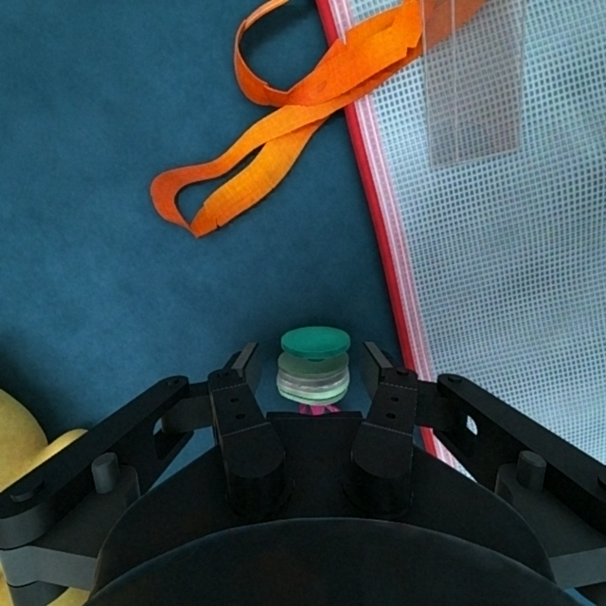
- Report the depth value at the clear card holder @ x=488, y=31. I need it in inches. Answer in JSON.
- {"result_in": 4.8}
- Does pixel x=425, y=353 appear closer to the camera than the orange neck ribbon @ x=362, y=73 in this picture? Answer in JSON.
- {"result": false}
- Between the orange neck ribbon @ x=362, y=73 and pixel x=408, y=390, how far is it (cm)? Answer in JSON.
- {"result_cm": 14.8}
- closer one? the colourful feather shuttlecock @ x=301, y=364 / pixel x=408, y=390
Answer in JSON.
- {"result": "pixel x=408, y=390"}
